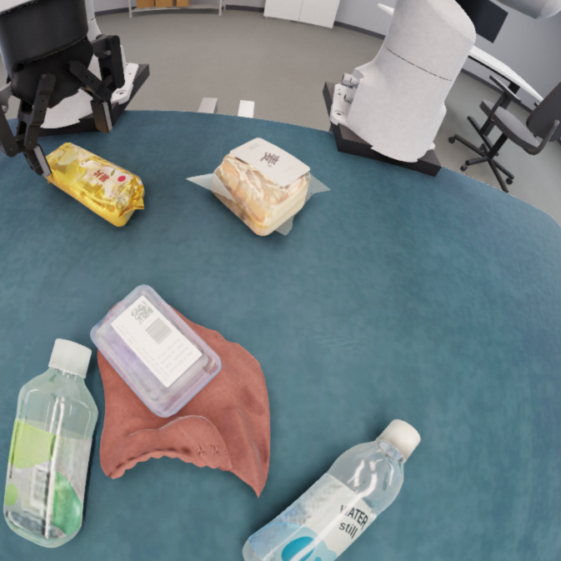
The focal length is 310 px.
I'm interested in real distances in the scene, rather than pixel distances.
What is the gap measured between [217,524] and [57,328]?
218 mm

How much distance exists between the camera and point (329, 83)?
1.630ft

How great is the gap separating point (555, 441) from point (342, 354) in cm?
35.1

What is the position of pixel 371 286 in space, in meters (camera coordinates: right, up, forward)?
(0.094, -0.005, 0.313)

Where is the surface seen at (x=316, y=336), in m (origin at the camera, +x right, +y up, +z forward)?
(0.032, -0.050, 0.274)

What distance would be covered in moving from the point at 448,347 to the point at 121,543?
1.171 feet

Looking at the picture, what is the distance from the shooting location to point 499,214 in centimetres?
44.8

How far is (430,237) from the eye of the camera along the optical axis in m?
0.371

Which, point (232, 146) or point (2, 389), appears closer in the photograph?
point (2, 389)

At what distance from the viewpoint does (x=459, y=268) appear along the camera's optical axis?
1.168ft

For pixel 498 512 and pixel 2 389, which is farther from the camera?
pixel 498 512

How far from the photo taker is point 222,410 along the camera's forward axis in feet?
0.714

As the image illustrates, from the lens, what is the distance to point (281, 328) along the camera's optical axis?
0.272 metres

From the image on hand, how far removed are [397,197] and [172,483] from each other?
0.412m

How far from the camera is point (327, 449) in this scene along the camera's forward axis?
226 mm

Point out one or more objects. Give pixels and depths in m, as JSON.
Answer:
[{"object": "yellow snack package", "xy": [98, 174], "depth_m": 0.283}, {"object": "packaged bread", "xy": [264, 187], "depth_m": 0.279}, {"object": "clear plastic box", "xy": [161, 348], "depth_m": 0.199}]

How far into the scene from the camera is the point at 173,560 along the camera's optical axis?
0.517 feet

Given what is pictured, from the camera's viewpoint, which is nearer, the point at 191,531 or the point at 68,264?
the point at 191,531
